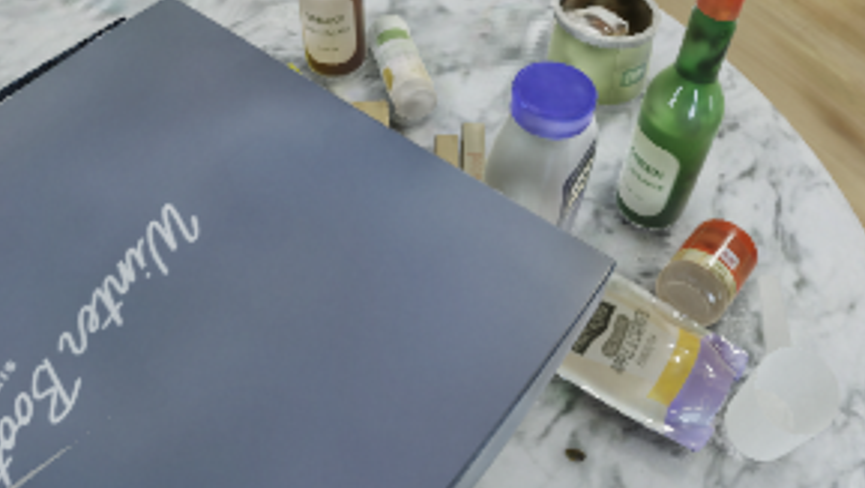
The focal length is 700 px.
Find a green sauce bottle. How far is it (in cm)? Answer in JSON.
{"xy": [659, 190], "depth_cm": 41.6}
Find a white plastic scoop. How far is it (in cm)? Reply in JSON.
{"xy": [779, 390], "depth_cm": 36.9}
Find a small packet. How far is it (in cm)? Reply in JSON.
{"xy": [630, 336], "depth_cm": 36.7}
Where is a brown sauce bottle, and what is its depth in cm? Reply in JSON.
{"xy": [336, 4], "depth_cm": 46.8}
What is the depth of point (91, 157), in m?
0.266
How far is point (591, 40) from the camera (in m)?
0.481
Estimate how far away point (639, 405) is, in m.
0.348
